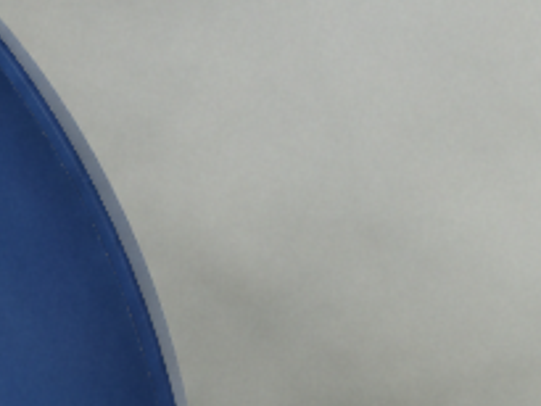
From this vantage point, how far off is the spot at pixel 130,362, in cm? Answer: Depth: 18.2 cm.
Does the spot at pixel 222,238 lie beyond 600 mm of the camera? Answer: No.
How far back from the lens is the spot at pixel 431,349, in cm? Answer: Somewhere near 33.0 cm.
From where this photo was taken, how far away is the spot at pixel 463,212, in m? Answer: Looks like 0.315 m.
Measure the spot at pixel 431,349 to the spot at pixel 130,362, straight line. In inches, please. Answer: Roughly 6.5 in.
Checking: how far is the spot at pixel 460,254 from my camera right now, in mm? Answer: The spot at pixel 460,254 sits about 319 mm away.
